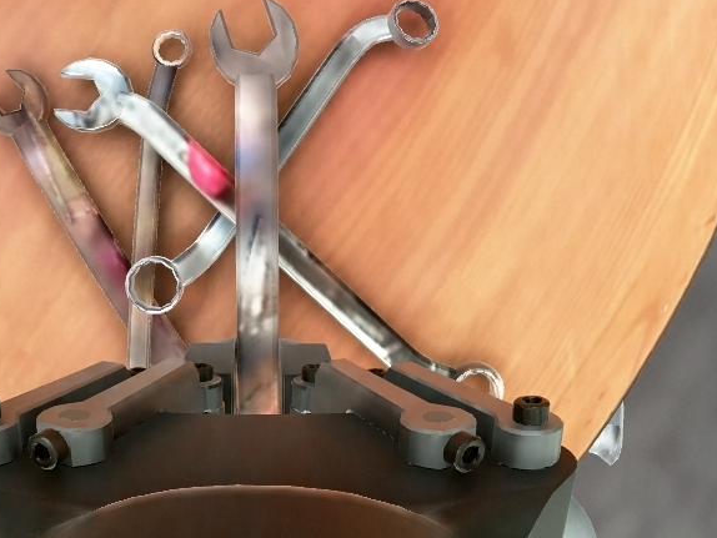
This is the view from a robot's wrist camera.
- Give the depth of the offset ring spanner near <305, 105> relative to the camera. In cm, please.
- I'd estimate 19.0cm.
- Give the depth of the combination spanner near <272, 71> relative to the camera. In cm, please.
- Depth: 16.5cm.
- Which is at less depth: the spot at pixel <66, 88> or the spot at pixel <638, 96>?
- Looks like the spot at pixel <66, 88>.
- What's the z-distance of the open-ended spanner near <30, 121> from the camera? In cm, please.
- Depth: 17.2cm.
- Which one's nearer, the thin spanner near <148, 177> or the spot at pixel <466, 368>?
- The thin spanner near <148, 177> sits closer.
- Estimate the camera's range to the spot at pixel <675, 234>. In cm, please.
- About 23.1cm from the camera.
